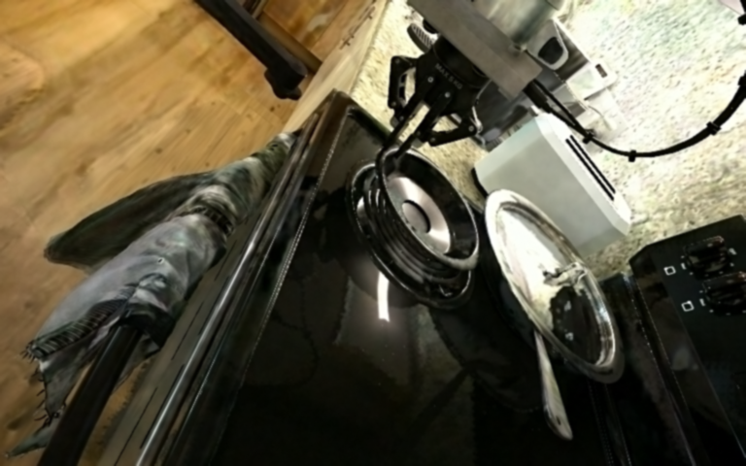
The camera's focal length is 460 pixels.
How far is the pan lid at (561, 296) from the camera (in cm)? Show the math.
Real span ≈ 30.7 cm
Opposite edges: (492, 193), (617, 380)
Span in the image = √((617 - 492)² + (380 - 193)²) = 225 px
Depth = focal length × real span / span in the image = 460 × 30.7 / 225 = 62.8 cm
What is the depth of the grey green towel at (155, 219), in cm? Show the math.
Real span ≈ 31.7 cm
Opposite edges: (49, 262), (277, 172)
Span in the image = √((277 - 49)² + (262 - 172)²) = 245 px
Depth = focal length × real span / span in the image = 460 × 31.7 / 245 = 59.5 cm
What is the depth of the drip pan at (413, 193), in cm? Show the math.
Real span ≈ 18.3 cm
Opposite edges: (381, 148), (475, 266)
Span in the image = √((475 - 381)² + (266 - 148)²) = 151 px
Depth = focal length × real span / span in the image = 460 × 18.3 / 151 = 55.7 cm
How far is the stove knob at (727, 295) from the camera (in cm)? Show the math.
Real span ≈ 4.5 cm
Opposite edges: (723, 275), (730, 309)
Span in the image = √((730 - 723)² + (309 - 275)²) = 35 px
Depth = focal length × real span / span in the image = 460 × 4.5 / 35 = 59.1 cm
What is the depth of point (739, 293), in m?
0.621
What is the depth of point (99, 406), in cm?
32.5
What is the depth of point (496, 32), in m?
0.415
